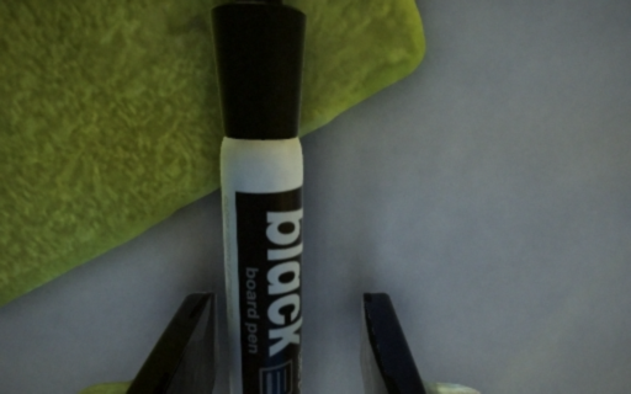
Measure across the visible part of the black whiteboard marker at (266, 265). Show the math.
Physical span ≈ 1.7 cm
Opposite edges: (224, 265), (301, 265)
Span in pixels = 301 − 224 = 77 px
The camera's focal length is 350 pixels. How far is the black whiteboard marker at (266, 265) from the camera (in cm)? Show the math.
Depth = focal length × physical span / span in pixels = 350 × 1.7 / 77 = 7.7 cm
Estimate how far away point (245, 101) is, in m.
0.064
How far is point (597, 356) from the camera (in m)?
0.102
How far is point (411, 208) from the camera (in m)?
0.091
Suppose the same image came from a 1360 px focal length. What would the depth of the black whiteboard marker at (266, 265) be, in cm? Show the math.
Depth = focal length × physical span / span in pixels = 1360 × 1.7 / 77 = 30.0 cm
